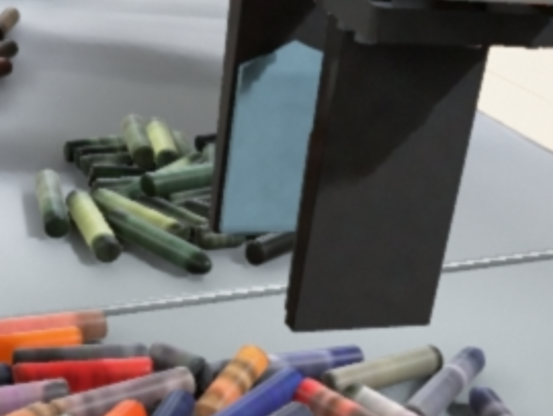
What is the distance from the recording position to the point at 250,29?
1.036 ft

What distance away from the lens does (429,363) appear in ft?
1.317

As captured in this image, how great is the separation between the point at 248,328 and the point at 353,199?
15.1 centimetres

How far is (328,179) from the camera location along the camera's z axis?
0.276 m

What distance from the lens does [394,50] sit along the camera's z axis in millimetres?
268

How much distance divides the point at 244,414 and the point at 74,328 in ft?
0.194

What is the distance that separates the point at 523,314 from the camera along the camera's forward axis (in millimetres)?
451

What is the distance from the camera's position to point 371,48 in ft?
0.874

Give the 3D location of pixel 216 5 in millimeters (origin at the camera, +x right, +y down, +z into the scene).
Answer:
(-32, -107, 781)

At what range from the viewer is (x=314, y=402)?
14.77 inches

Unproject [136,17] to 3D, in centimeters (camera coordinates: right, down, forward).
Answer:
(-7.0, -9.5, 74.1)

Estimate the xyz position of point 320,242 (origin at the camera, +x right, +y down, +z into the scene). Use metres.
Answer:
(0.008, 0.007, 0.282)

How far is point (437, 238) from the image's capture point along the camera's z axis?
11.45 inches

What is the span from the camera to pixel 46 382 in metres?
0.369
